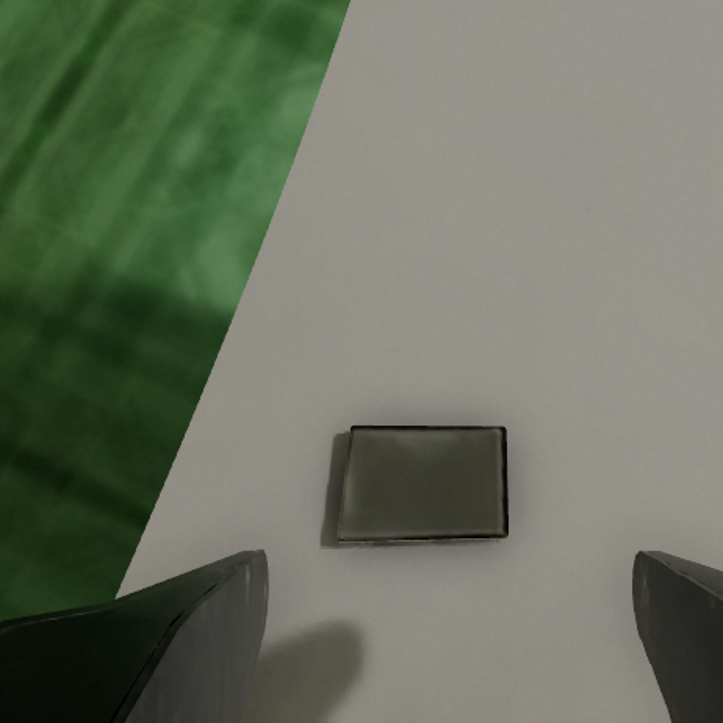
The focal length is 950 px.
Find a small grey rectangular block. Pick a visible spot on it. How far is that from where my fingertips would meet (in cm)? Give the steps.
Where the fingertips would meet: pixel (450, 578), depth ≈ 9.7 cm
Small grey rectangular block: pixel (434, 493), depth ≈ 12.9 cm
Ahead = object depth - fingertip depth = 12.9 - 9.7 = 3.2 cm
Right of the fingertips ≈ -0.1 cm
Down from the fingertips ≈ -0.4 cm
Straight-line distance = √(ahead² + right² + down²) = √(3.2² + (-0.1)² + (-0.4)²) = 3.2 cm
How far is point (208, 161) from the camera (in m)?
0.44
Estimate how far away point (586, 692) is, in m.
0.13
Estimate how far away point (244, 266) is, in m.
0.42
